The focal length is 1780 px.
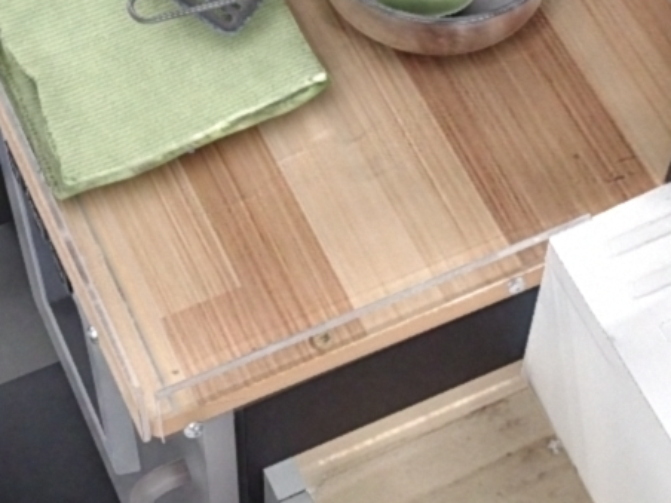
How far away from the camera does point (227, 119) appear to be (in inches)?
25.09

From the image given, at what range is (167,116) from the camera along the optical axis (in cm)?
63.7

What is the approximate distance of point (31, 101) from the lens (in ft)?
2.123

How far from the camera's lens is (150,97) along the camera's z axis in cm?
64.3

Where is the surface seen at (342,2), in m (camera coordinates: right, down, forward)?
(0.002, -0.093, 0.661)

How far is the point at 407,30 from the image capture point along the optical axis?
64.9 cm

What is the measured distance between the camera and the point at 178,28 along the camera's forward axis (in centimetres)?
66.1

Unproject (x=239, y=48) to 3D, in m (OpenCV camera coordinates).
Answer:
(-0.035, -0.075, 0.655)

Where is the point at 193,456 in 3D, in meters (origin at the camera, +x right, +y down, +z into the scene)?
(-0.054, 0.078, 0.685)

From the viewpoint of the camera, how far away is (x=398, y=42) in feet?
2.157

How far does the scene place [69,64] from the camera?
65.2 centimetres

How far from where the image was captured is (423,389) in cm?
67.2
